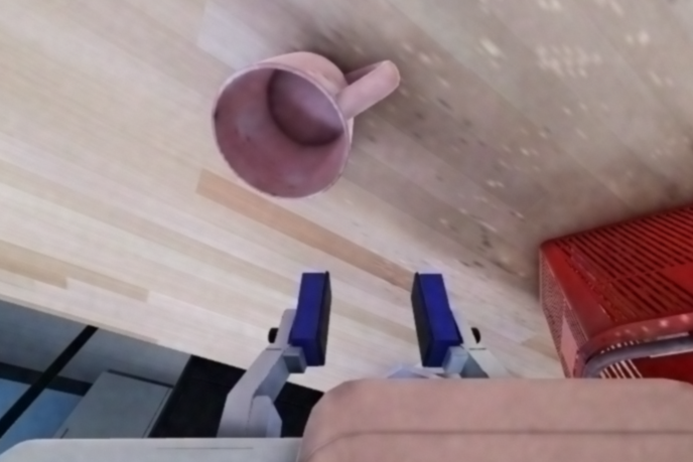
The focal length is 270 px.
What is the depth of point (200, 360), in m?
0.70
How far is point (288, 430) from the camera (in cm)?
70.2
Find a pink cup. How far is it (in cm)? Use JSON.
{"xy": [294, 134], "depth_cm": 24.8}
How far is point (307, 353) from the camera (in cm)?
10.3
